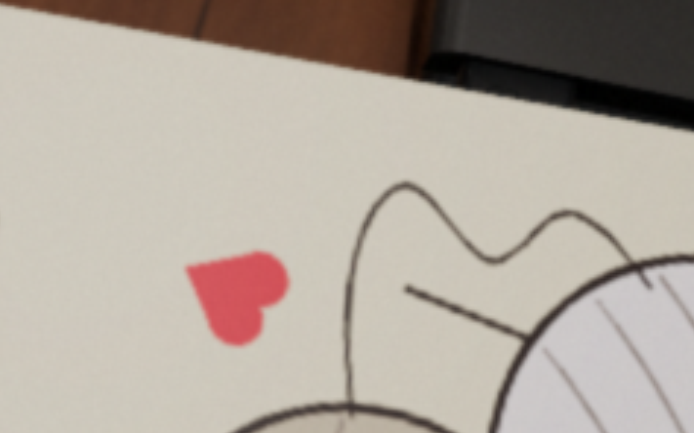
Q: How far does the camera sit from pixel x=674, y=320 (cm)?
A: around 47.8 cm
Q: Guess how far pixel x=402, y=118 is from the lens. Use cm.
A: around 47.7 cm
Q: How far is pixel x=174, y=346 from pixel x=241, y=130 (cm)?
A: around 4.4 cm
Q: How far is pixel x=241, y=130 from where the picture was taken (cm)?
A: around 46.7 cm
